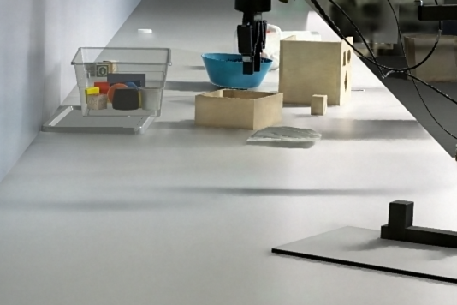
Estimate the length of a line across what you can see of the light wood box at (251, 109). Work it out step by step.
True size ≈ 18.3 cm
Edge pixels: (195, 106), (282, 112)
Size in pixels = √((282 − 195)² + (112 − 106)²) = 87 px
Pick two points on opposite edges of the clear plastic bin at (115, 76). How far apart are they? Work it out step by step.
True size ≈ 17.7 cm
Edge pixels: (77, 82), (165, 82)
Size in pixels = 165 − 77 = 88 px
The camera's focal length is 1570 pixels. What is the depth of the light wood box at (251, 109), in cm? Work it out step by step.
Distance = focal length × true size ÷ size in pixels = 1570 × 18.3 ÷ 87 = 330.2 cm
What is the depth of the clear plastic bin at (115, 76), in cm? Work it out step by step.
Distance = focal length × true size ÷ size in pixels = 1570 × 17.7 ÷ 88 = 315.8 cm
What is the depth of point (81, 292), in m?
1.787
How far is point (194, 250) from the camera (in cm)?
201.2
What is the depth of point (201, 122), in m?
3.148
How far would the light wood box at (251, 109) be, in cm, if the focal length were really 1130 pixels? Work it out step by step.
Distance = focal length × true size ÷ size in pixels = 1130 × 18.3 ÷ 87 = 237.7 cm
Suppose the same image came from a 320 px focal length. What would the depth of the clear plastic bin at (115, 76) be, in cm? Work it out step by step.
Distance = focal length × true size ÷ size in pixels = 320 × 17.7 ÷ 88 = 64.4 cm
